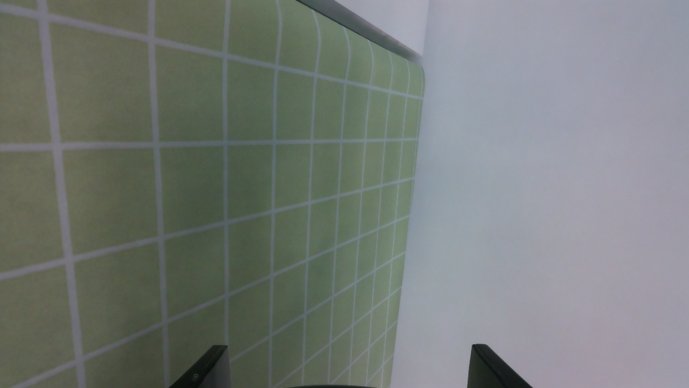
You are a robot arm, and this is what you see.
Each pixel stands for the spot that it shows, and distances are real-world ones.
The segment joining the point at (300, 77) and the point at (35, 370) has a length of 8.1 inches.
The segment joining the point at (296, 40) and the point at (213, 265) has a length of 6.0 inches.
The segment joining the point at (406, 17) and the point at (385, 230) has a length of 8.9 inches.
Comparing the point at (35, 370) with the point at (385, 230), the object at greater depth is the point at (385, 230).
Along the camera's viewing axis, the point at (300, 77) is 9.7 inches out.
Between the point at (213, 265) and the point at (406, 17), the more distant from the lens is the point at (406, 17).
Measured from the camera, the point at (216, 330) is 8.7 inches away.
